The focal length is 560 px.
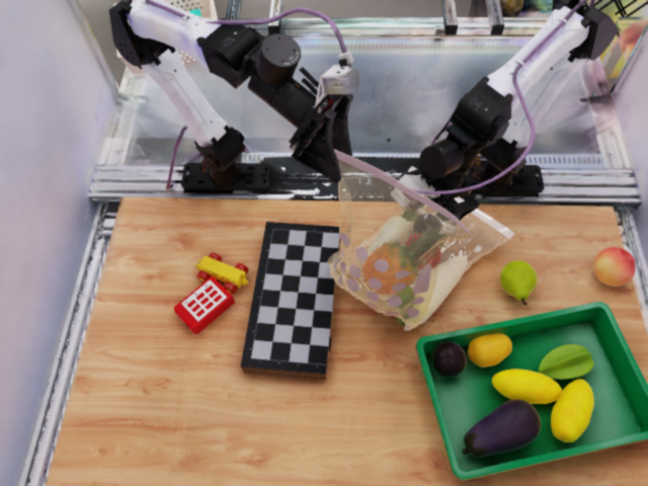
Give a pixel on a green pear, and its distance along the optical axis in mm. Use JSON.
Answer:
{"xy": [516, 284], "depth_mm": 1076}

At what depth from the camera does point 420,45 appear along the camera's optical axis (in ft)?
4.908

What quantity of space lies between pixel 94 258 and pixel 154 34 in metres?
0.547

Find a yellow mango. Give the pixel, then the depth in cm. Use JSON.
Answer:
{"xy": [574, 396], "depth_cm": 96.8}

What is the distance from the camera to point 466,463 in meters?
0.970

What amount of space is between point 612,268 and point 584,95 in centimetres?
52.3

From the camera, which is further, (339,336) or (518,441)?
(339,336)

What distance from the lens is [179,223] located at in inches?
48.89

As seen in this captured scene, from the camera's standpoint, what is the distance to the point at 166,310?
3.733ft

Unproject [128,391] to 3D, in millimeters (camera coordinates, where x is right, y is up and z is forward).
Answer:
(-369, -280, 1057)

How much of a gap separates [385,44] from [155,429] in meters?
1.105

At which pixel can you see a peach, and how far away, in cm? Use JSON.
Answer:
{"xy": [611, 272], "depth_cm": 108.1}

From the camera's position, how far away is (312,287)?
111.0cm

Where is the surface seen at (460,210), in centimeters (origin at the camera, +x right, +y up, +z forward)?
(25.1, 6.1, 103.4)

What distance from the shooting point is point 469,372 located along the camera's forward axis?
1.049 m

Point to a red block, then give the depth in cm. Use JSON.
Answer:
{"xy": [200, 304], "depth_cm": 110.4}

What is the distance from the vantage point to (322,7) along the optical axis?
2747 millimetres

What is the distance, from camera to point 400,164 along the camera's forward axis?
4.247ft

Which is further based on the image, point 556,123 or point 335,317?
point 556,123

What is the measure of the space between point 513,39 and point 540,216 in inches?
21.90

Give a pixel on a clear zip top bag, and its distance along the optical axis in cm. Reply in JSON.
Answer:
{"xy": [380, 215], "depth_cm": 90.2}

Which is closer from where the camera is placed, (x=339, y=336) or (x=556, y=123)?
(x=339, y=336)

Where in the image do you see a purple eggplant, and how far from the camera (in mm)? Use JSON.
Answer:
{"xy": [520, 423], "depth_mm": 928}
